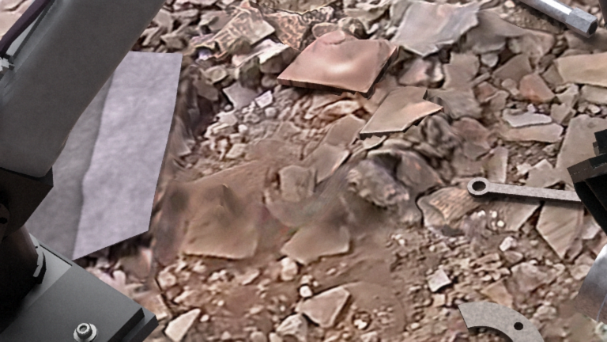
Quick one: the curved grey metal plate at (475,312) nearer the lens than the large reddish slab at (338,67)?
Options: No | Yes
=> Yes
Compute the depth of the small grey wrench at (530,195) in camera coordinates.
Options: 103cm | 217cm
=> 103cm
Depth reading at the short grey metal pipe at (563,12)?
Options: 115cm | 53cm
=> 115cm
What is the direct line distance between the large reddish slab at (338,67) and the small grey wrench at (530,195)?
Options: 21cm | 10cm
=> 21cm
